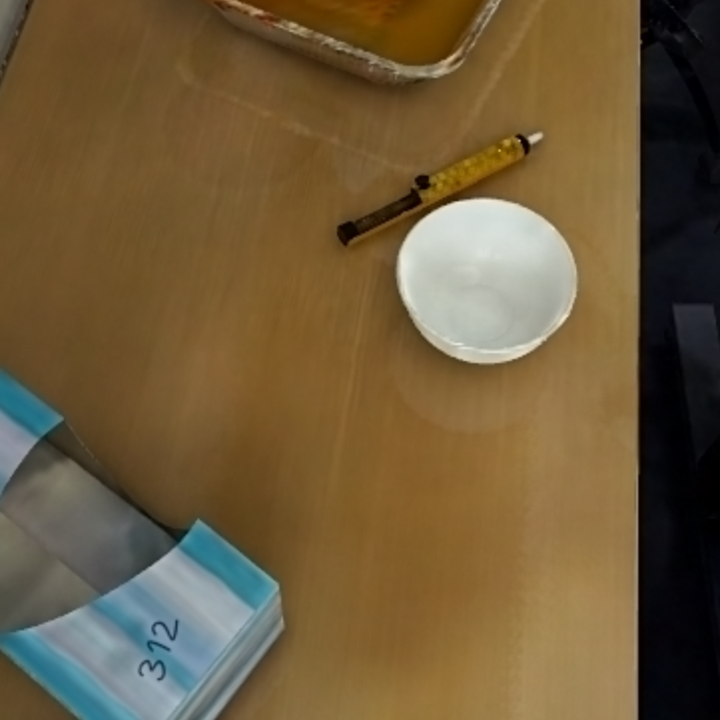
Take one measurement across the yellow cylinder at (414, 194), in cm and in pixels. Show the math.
True size: about 16.9 cm
Edge pixels: (337, 234), (520, 141)
Size in pixels = sqrt((520 - 337)^2 + (234 - 141)^2) = 205 px
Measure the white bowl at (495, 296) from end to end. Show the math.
True size: about 12.6 cm
Edge pixels: (424, 217), (546, 339)
Size in pixels = sqrt((546 - 424)^2 + (339 - 217)^2) = 173 px
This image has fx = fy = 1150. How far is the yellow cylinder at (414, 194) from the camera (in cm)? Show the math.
Distance = focal length * true size / size in pixels = 1150 * 16.9 / 205 = 94.8 cm
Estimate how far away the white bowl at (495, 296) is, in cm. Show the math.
Distance = focal length * true size / size in pixels = 1150 * 12.6 / 173 = 83.8 cm
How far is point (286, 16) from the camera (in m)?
0.99
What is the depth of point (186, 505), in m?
0.77
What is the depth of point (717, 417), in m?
1.63
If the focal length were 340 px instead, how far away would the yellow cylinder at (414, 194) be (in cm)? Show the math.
Distance = focal length * true size / size in pixels = 340 * 16.9 / 205 = 28.0 cm
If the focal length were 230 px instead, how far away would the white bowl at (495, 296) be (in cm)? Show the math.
Distance = focal length * true size / size in pixels = 230 * 12.6 / 173 = 16.8 cm
